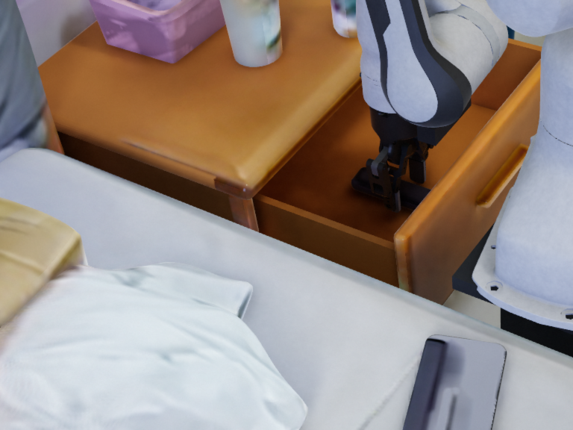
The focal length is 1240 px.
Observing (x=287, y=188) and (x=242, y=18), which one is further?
(x=287, y=188)

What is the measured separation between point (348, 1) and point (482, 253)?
0.48 m

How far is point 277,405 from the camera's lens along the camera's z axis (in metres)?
1.10

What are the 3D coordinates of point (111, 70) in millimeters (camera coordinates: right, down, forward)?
(-233, -192, 1651)

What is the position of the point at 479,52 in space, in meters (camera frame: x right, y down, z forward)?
(0.216, -0.181, 1.389)

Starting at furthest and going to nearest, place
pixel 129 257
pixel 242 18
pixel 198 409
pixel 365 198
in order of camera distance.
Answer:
pixel 365 198, pixel 242 18, pixel 129 257, pixel 198 409

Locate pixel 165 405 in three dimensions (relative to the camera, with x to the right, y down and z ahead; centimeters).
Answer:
(-10.5, 16.5, 107.2)

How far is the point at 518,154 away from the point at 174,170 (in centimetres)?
43.6

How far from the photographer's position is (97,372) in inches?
44.10

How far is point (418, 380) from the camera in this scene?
1145 mm

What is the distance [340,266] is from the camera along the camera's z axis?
131.2 cm

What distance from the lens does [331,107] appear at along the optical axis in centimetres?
154.6

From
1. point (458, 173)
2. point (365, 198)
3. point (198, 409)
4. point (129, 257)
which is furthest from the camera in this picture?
point (365, 198)

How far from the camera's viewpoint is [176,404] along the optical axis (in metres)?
1.08

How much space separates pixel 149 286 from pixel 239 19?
479 mm

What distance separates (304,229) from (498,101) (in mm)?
434

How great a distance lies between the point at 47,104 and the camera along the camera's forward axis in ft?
5.14

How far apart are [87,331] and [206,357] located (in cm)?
11.4

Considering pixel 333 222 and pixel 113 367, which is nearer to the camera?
pixel 113 367

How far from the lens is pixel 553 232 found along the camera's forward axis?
1.17 meters

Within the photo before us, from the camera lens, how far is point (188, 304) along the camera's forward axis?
1182 mm

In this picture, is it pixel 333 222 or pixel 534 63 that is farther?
pixel 534 63

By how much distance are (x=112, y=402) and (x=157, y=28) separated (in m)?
0.65
